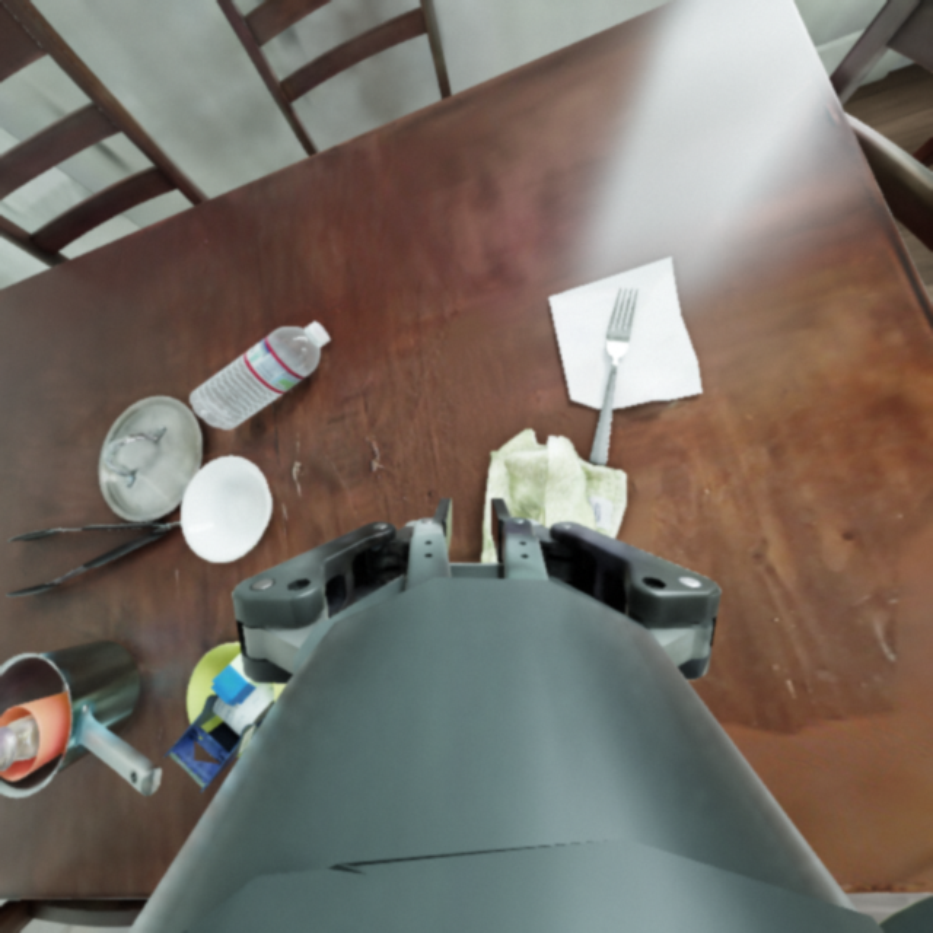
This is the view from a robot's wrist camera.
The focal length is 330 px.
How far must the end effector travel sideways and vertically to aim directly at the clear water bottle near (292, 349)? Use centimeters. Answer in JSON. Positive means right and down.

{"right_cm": -22.1, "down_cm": -12.9}

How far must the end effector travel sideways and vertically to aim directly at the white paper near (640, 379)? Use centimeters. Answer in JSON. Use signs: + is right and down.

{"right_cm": 19.6, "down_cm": -8.8}

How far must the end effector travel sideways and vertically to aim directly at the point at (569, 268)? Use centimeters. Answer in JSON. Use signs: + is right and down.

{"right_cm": 12.7, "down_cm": -22.8}

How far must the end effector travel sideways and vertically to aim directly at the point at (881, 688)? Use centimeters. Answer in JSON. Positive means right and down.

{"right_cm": 37.9, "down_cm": 19.6}

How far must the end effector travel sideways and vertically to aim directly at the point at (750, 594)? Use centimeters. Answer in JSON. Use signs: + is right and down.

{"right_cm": 28.4, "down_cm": 12.7}

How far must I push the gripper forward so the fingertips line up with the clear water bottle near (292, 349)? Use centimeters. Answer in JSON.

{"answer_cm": 25.4}

